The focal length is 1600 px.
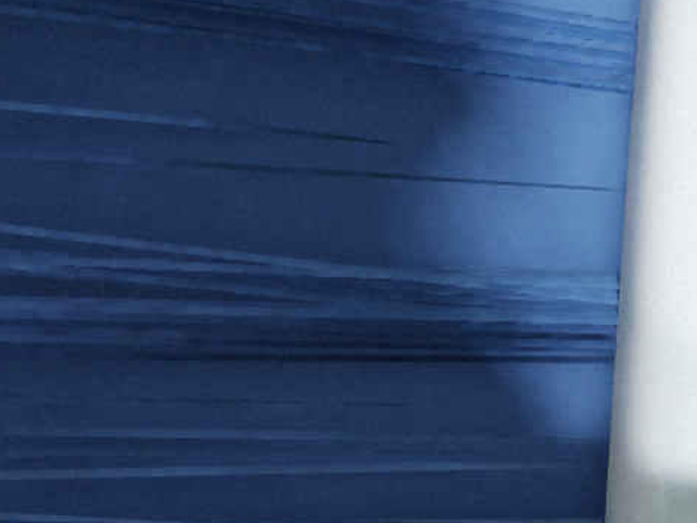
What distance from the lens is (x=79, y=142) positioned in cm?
10.0

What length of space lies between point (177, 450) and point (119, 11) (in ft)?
0.09

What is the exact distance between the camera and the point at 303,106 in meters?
0.10

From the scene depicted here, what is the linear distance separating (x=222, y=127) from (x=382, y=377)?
0.063 feet

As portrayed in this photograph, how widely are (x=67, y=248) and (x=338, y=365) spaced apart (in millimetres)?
19

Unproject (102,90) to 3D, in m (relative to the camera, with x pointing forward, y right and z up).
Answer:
(0.100, -0.015, 0.011)

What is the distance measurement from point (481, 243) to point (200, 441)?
2.2 cm

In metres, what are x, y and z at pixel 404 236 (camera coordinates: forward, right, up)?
(0.103, 0.004, 0.002)

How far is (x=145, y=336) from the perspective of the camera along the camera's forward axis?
99 mm

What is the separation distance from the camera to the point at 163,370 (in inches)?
4.00

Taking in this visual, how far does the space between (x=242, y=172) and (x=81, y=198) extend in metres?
0.01

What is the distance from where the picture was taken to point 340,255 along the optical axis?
4.04 inches

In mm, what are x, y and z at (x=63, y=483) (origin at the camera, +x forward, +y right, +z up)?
(101, -18, -14)

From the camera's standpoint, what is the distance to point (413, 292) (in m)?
0.10

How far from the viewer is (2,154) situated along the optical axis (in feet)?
0.33

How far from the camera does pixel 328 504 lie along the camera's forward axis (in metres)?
0.10

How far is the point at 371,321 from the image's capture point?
0.334ft
